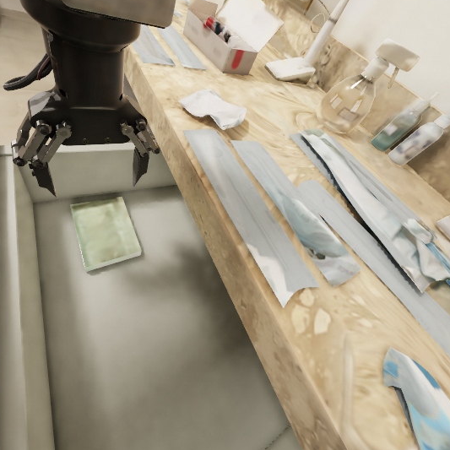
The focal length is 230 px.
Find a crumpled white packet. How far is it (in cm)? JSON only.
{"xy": [228, 116], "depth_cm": 32.6}
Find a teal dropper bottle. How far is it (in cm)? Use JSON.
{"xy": [415, 114], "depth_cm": 43.2}
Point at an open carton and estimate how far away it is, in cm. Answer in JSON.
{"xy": [255, 24], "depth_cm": 47.0}
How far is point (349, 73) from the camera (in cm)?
56.1
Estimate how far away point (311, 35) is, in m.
0.63
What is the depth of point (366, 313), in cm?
21.6
